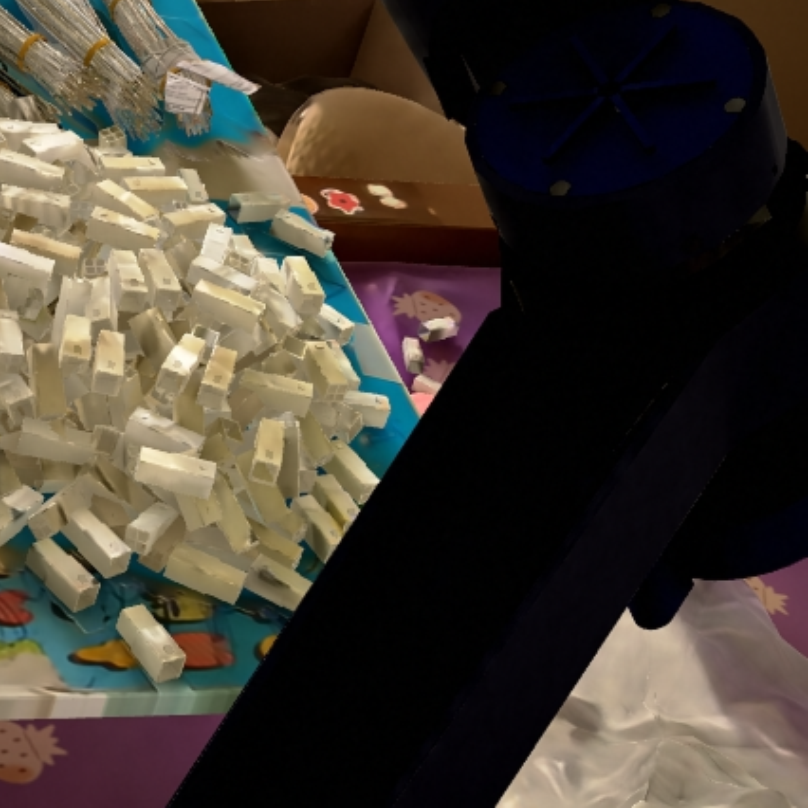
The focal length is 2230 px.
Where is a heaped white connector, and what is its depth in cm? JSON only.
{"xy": [38, 272], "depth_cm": 81.3}
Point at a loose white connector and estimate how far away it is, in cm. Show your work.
Location: (162, 659)
Endpoints: (124, 609), (176, 676)
Size in the image = sqrt((176 - 124)^2 + (676 - 609)^2) = 85 px
Actual size: about 2.8 cm
Distance from the camera = focal length * actual size / size in the image = 2230 * 2.8 / 85 = 73.5 cm
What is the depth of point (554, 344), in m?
0.374
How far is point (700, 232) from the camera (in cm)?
35.4
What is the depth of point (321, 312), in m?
0.909
